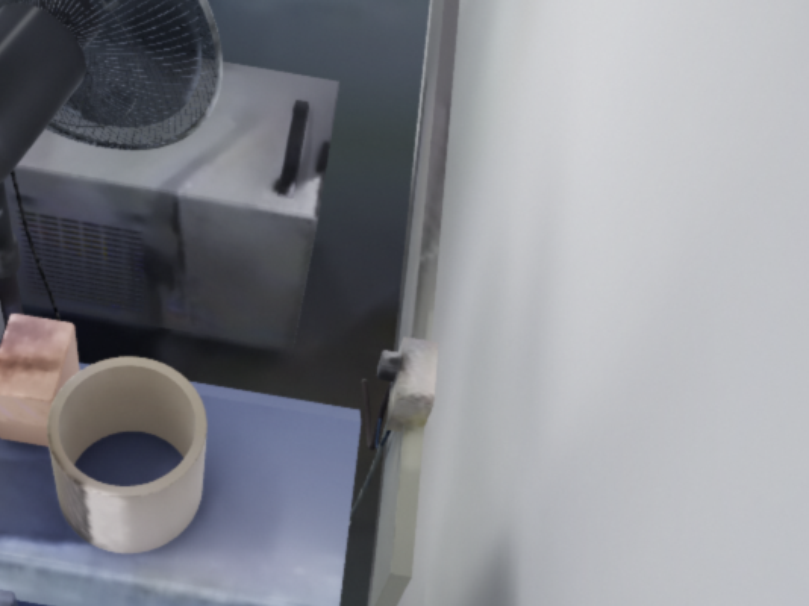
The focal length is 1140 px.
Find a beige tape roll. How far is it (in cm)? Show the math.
Pixel: (162, 500)
Edges: (127, 356), (127, 552)
Size in the image = 552 - 356 = 196 px
Actual size ≈ 11.2 cm
Distance from the camera = focal length · actual size / size in the image = 1140 · 11.2 / 196 = 65.1 cm
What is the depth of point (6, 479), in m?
0.667
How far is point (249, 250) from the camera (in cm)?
177.6
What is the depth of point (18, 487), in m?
0.665
